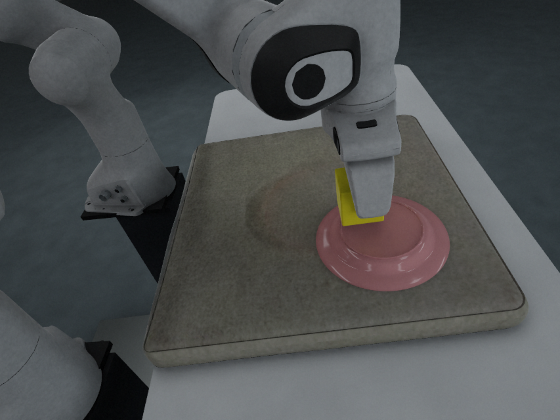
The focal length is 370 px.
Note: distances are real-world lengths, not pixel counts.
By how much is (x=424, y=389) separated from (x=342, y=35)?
16.18 inches

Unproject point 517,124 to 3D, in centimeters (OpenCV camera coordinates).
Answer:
(131.2, -47.2, 202.8)

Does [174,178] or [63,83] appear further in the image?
[174,178]

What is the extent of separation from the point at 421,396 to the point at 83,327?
1426mm

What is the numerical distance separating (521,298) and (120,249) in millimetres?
1697

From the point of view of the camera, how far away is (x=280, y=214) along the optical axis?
2.130 ft

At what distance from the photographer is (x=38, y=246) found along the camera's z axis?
189.9 cm

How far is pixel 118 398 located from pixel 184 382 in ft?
0.66

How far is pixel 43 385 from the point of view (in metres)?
0.50

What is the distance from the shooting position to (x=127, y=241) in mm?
1824

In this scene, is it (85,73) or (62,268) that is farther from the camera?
(62,268)

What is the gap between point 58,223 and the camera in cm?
201.3

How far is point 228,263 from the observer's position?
23.00 inches

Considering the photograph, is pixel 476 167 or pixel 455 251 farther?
pixel 476 167

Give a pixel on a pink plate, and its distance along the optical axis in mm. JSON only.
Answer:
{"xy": [388, 242], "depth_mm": 535}

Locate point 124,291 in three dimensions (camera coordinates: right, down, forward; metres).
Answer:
(-0.654, 0.344, 1.592)

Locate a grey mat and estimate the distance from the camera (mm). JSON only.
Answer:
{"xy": [230, 268], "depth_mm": 576}

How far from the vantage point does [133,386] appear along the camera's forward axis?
2.223 ft

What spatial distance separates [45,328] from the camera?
57.1 centimetres
